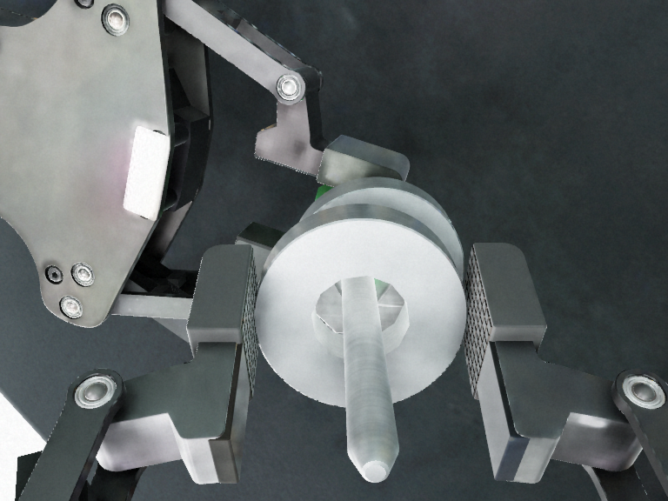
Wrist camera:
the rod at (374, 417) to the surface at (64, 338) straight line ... 26.1 centimeters
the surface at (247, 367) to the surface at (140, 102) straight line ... 6.8 centimeters
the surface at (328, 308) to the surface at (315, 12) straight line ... 12.4 centimeters
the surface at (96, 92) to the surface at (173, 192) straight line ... 2.8 centimeters
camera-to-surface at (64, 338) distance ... 29.8 centimeters
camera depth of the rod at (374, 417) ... 7.5 centimeters
